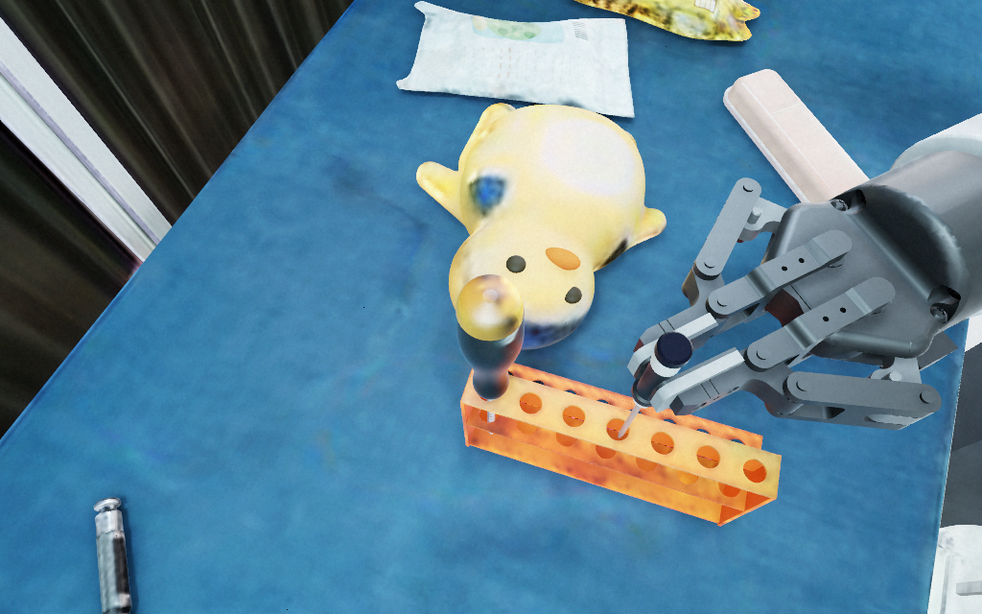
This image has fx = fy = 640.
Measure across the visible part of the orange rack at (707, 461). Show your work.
Actual span: about 17.3 cm
Edges: (461, 398), (777, 491)
Span in pixels = sqrt((777 - 461)^2 + (491 - 398)^2) = 329 px
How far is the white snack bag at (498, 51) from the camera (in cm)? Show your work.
Actual span: about 19.5 cm
Edges: (419, 42), (628, 68)
Span in pixels = sqrt((628 - 419)^2 + (68 - 42)^2) = 211 px
Distance from the camera = focal length * actual span / span in pixels = 640 * 19.5 / 211 = 59.1 cm
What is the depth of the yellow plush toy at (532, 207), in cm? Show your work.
Actual span: about 17.4 cm
Edges: (451, 300), (610, 120)
Span in pixels = sqrt((610 - 451)^2 + (300 - 120)^2) = 240 px
Distance from the camera = focal length * actual span / span in pixels = 640 * 17.4 / 240 = 46.4 cm
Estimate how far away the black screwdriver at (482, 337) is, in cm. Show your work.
Actual span: about 2.8 cm
Edges: (457, 337), (523, 337)
Span in pixels = 523 - 457 = 66 px
Distance from the camera = focal length * actual span / span in pixels = 640 * 2.8 / 66 = 27.2 cm
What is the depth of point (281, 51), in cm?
78.8
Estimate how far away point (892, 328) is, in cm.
26.6
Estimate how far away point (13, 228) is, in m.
0.524
